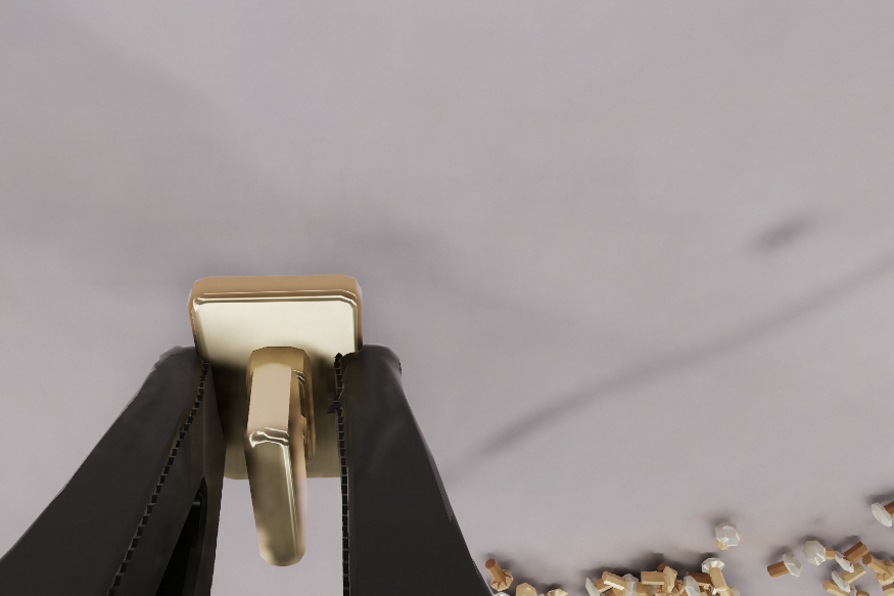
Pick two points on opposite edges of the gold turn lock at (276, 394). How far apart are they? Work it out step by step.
True size ≈ 3.0 cm
Endpoints: (274, 275), (279, 566)
Size in the image = √((279 − 274)² + (566 − 275)²) = 291 px
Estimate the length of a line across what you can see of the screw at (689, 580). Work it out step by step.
True size ≈ 1.3 cm
Endpoints: (648, 585), (723, 576)
Size in the image = √((723 − 648)² + (585 − 576)²) = 76 px
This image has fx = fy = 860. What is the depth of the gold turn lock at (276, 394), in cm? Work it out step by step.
Distance = focal length × true size / size in the image = 860 × 3.0 / 291 = 8.9 cm
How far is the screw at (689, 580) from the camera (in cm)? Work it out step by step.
Distance = focal length × true size / size in the image = 860 × 1.3 / 76 = 14.7 cm
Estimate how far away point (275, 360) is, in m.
0.087
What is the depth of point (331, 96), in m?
0.099
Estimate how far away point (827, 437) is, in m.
0.141
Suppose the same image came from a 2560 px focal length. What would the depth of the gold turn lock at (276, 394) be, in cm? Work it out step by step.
Distance = focal length × true size / size in the image = 2560 × 3.0 / 291 = 26.4 cm
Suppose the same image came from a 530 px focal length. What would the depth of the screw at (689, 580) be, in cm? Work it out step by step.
Distance = focal length × true size / size in the image = 530 × 1.3 / 76 = 9.1 cm
